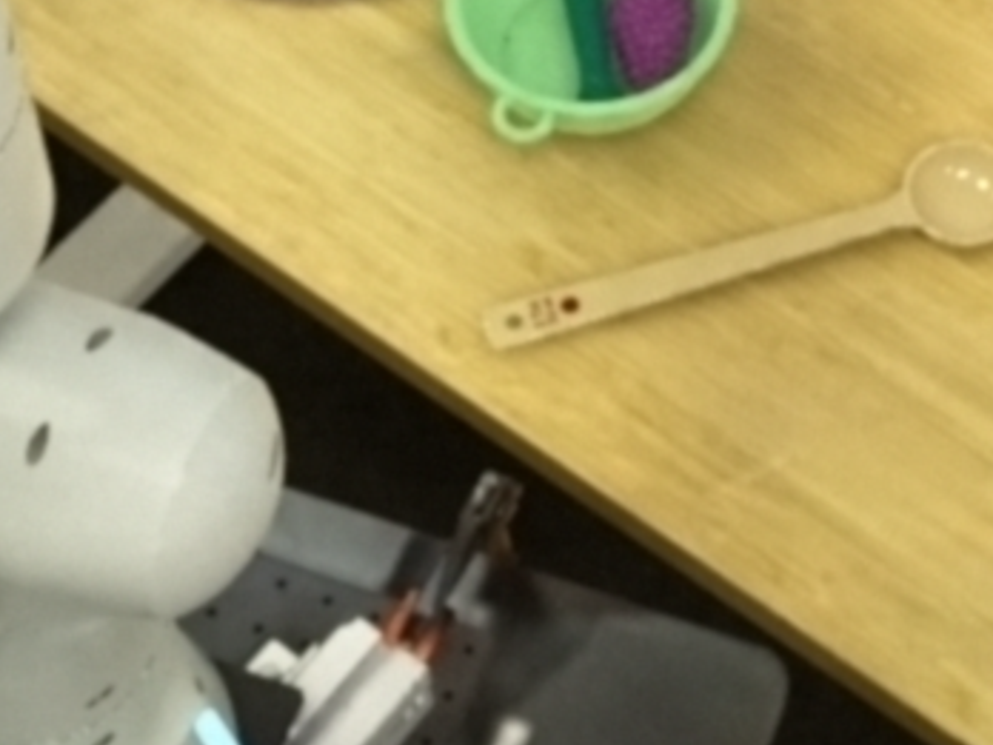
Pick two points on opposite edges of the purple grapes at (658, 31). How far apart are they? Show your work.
Physical span ≈ 4.7 cm
Edge pixels: (610, 31), (693, 31)
Span in pixels = 693 - 610 = 83 px
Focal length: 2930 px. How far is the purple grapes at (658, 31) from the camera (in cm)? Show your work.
Distance from the camera = focal length * physical span / span in pixels = 2930 * 4.7 / 83 = 165.9 cm
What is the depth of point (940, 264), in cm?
158.1
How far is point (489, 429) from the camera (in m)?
1.52
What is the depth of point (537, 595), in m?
1.49
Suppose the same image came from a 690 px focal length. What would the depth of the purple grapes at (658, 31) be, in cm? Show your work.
Distance from the camera = focal length * physical span / span in pixels = 690 * 4.7 / 83 = 39.1 cm
